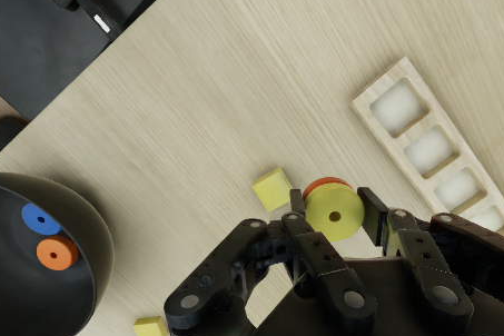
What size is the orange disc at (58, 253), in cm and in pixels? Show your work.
Physical size ≈ 3.6 cm
Edges: (44, 239), (70, 265)
Apparent size = √((70 - 44)² + (265 - 239)²) = 37 px
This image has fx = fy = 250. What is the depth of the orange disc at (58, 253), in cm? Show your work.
Depth = focal length × physical size / apparent size = 250 × 3.6 / 37 = 24.3 cm
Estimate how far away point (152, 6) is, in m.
0.203
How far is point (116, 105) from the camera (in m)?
0.228
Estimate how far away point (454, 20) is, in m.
0.203
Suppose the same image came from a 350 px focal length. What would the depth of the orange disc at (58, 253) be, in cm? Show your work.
Depth = focal length × physical size / apparent size = 350 × 3.6 / 37 = 34.1 cm
